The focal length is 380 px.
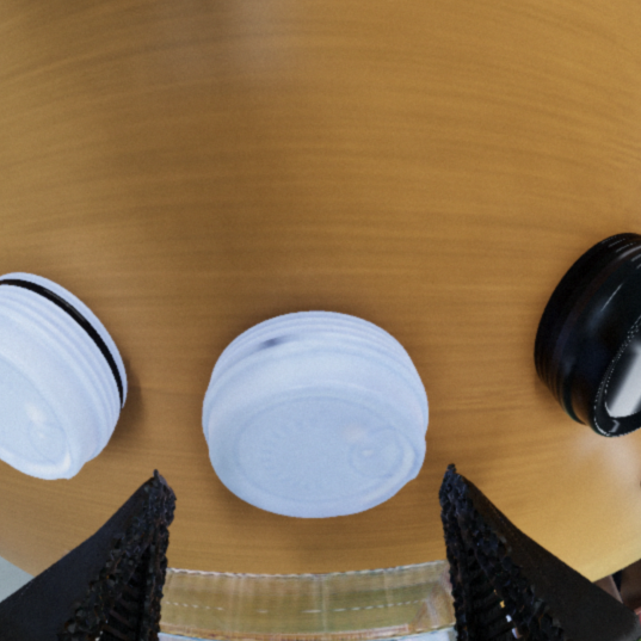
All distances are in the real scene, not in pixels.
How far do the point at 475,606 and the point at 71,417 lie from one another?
5.56 inches

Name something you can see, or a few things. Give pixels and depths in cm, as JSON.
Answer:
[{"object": "black lid", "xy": [612, 266], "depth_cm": 10.3}, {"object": "white lid", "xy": [11, 289], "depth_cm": 10.3}]

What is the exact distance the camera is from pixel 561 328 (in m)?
0.118

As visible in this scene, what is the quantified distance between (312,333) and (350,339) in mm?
12

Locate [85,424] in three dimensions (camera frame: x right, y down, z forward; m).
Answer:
(-0.080, 0.036, 0.108)

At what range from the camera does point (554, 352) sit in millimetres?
121

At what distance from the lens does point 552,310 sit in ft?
0.410

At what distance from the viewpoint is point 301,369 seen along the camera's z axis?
104 millimetres

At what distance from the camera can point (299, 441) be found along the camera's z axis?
0.116 m

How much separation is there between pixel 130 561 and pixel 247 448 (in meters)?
0.053

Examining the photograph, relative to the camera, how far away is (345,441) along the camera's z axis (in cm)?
11.7

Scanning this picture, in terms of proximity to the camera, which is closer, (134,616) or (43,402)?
(134,616)

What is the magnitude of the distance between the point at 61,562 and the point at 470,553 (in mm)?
113

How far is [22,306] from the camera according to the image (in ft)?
0.320

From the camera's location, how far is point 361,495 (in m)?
0.132

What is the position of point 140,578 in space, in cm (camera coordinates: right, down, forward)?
(-5.4, 7.9, 8.7)

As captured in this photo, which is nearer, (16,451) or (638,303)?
(638,303)
